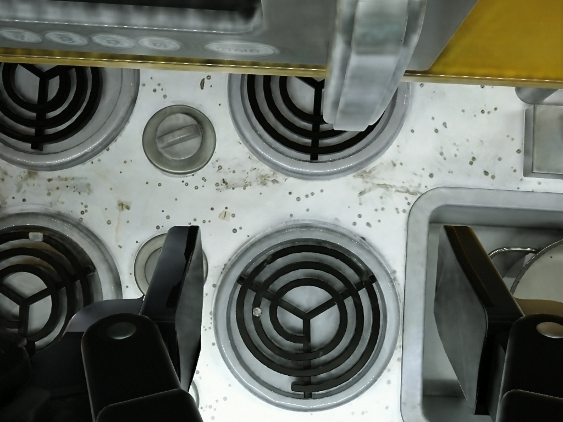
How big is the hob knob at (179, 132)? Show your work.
Actual size ≈ 3.5 cm
Edge pixels: (179, 113), (179, 161)
Size in pixels = 161 - 113 = 48 px
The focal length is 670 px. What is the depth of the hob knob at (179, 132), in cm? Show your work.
Depth = focal length × actual size / size in pixels = 670 × 3.5 / 48 = 48.9 cm
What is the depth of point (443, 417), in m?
0.499
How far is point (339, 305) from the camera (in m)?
0.473
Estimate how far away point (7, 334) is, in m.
0.101
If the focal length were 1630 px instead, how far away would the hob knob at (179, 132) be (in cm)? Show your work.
Depth = focal length × actual size / size in pixels = 1630 × 3.5 / 48 = 118.9 cm
